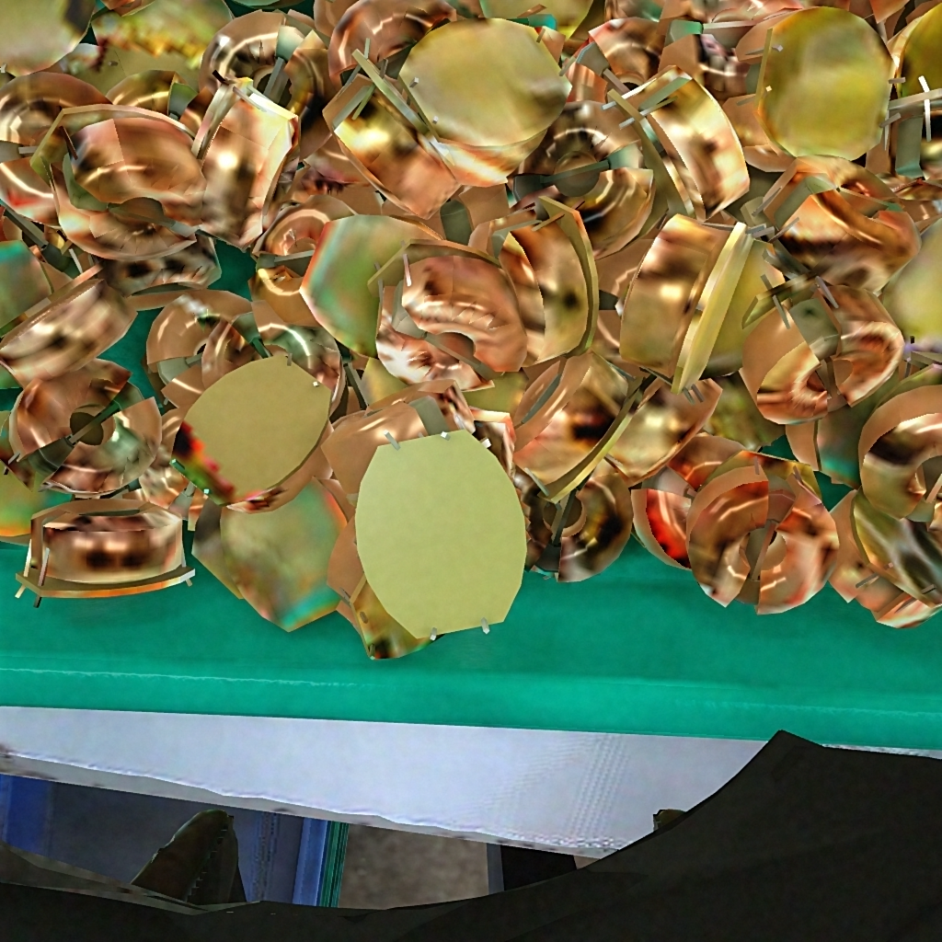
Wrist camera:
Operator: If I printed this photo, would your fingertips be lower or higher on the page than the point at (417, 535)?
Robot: In the photo, the fingertips appear lower than the point at (417, 535).
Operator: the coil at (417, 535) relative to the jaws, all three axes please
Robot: 6mm left, 10mm up and 55mm forward, gripper frame.
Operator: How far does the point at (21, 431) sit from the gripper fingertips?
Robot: Around 133mm to the point at (21, 431).
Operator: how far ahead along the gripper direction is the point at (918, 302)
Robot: 105mm ahead.
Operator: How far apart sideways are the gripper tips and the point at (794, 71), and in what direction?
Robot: 64mm right or so.
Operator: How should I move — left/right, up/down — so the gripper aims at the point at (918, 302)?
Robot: Shift 94mm right and 35mm up.
